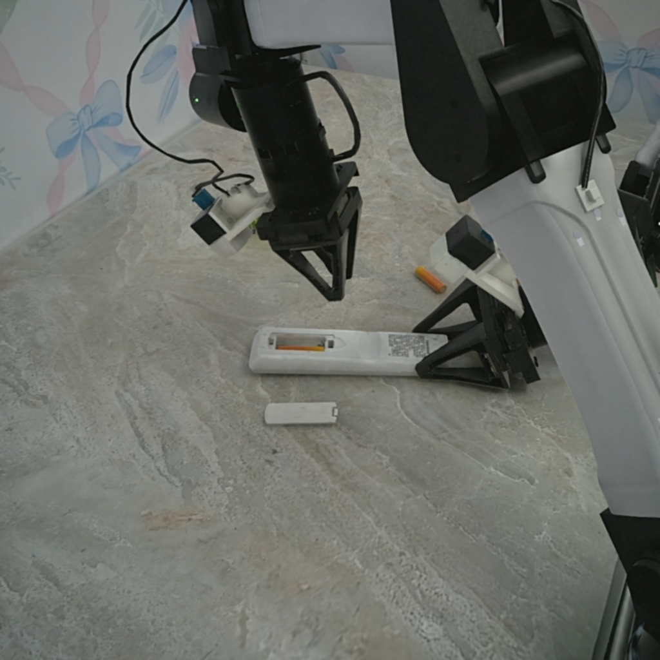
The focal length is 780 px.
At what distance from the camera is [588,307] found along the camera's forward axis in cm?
40.0

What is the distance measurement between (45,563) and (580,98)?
0.47 meters

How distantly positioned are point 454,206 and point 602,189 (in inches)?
22.10

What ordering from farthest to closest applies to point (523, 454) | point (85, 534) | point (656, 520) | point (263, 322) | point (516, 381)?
point (263, 322) → point (516, 381) → point (523, 454) → point (85, 534) → point (656, 520)

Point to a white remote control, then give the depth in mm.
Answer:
(400, 353), 714 mm

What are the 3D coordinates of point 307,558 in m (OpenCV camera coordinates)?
(-0.017, 0.165, 0.565)

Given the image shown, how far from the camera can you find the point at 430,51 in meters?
0.39

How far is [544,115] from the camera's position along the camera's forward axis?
15.69 inches

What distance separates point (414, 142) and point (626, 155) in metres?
0.74

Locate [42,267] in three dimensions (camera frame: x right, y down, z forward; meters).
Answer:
(-0.317, -0.069, 0.864)

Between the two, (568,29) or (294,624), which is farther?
(294,624)

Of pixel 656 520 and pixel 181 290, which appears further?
pixel 181 290

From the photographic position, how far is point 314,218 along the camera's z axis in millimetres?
622

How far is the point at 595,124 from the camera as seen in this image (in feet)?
1.32

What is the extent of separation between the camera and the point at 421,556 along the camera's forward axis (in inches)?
22.24

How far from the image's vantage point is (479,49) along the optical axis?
38.0cm

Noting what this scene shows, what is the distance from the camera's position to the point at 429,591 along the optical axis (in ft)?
1.78

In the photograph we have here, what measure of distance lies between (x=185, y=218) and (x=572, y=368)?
2.040ft
